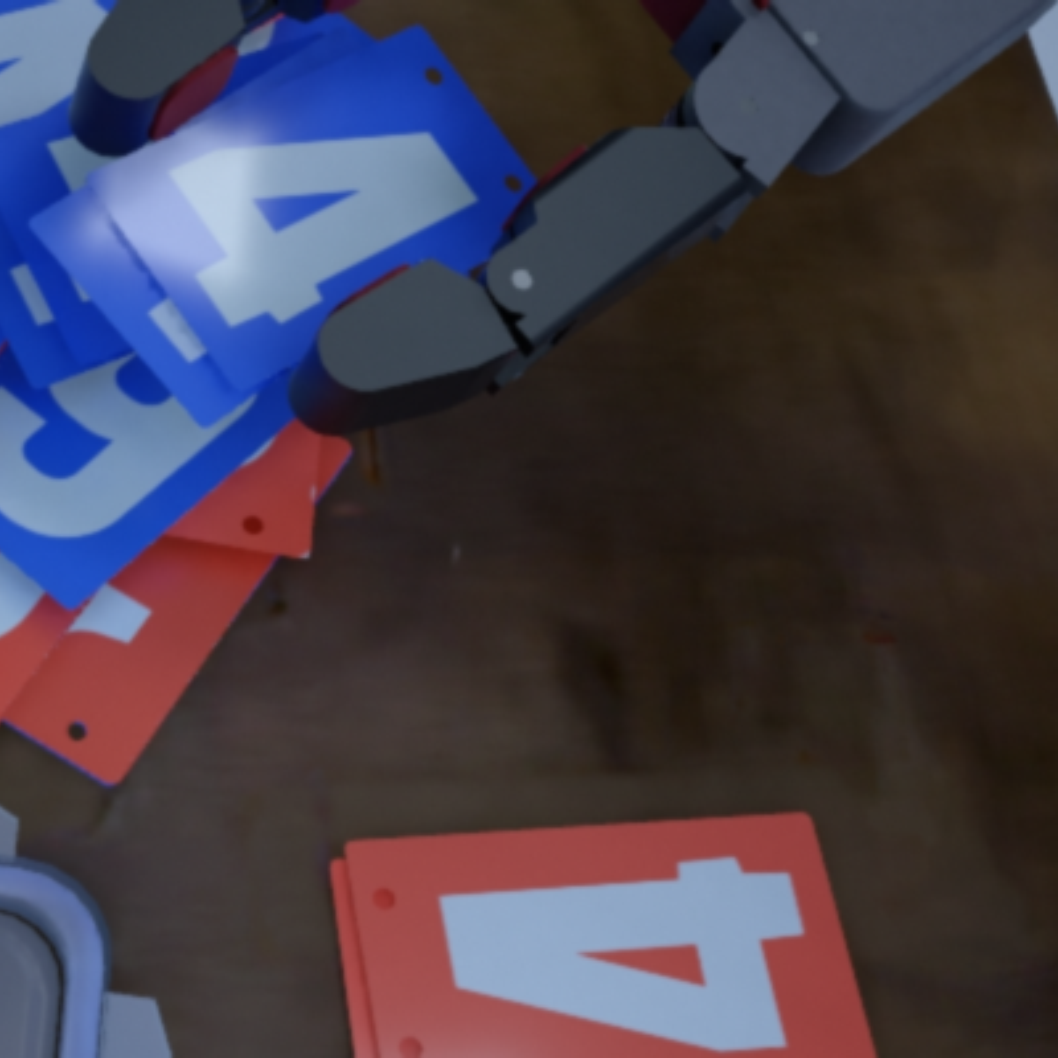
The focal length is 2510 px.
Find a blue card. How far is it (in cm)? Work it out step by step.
Location: (96, 231)
Edges: (55, 202), (250, 397)
Size in the image = sqrt((250 - 55)^2 + (397 - 202)^2) = 276 px
Actual size: about 7.9 cm
Distance = focal length * actual size / size in the image = 2510 * 7.9 / 276 = 71.8 cm
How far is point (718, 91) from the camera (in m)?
0.743
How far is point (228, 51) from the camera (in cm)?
71.5
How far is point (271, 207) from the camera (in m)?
0.747
